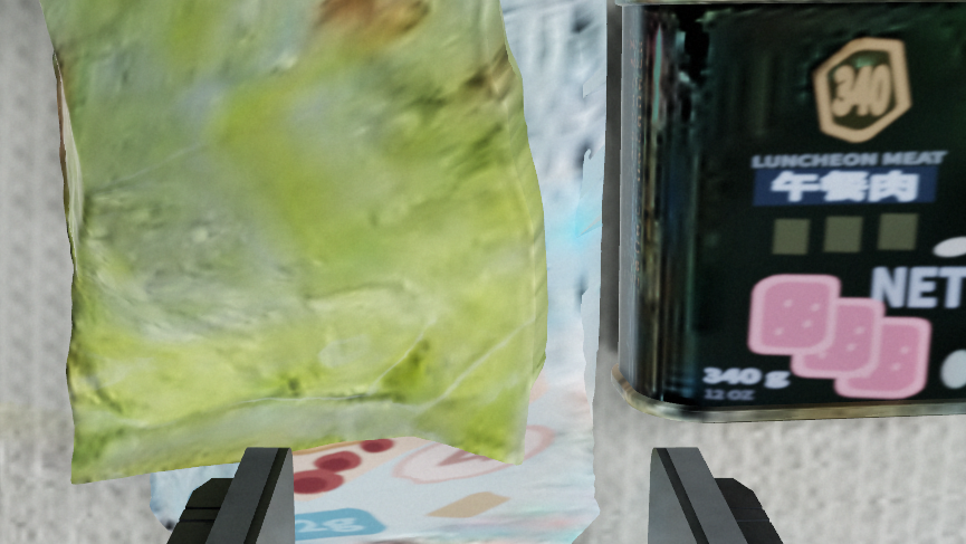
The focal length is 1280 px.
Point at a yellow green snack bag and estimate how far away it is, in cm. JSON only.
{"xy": [259, 134], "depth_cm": 22.3}
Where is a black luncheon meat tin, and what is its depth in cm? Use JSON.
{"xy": [790, 168], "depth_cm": 26.9}
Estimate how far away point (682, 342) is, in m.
0.275
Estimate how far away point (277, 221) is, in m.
0.228
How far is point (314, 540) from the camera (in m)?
0.287
